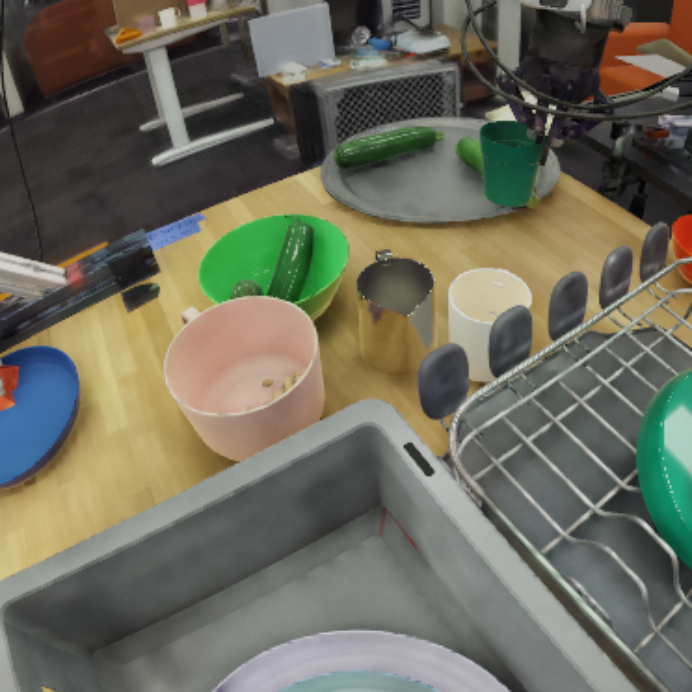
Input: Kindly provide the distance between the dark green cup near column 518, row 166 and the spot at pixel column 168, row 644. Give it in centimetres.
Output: Just about 55.6 cm.
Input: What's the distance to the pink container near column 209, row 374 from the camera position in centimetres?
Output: 48.7 cm, roughly.
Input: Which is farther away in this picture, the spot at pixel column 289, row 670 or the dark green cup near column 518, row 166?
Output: The dark green cup near column 518, row 166 sits farther back.
